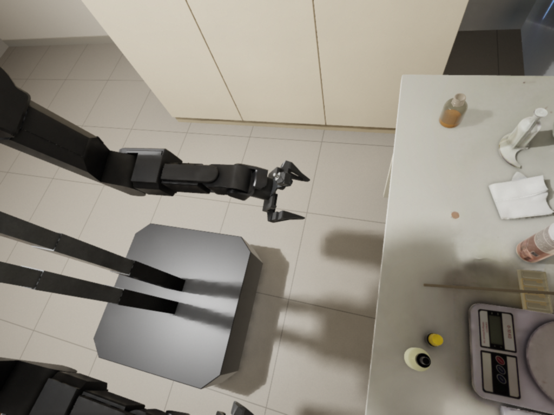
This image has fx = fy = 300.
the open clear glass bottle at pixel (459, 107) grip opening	5.4 centimeters
